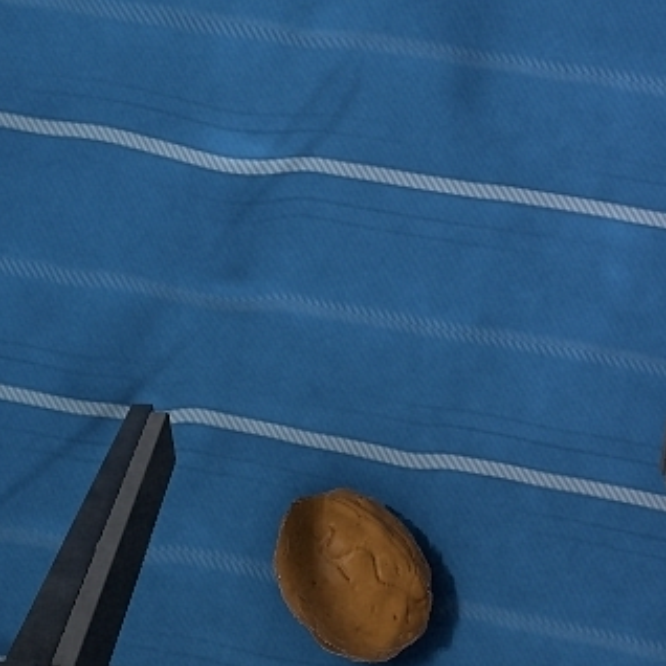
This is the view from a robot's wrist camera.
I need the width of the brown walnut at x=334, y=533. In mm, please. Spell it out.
Thirty-two millimetres
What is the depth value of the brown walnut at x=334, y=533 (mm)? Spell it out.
Two hundred two millimetres
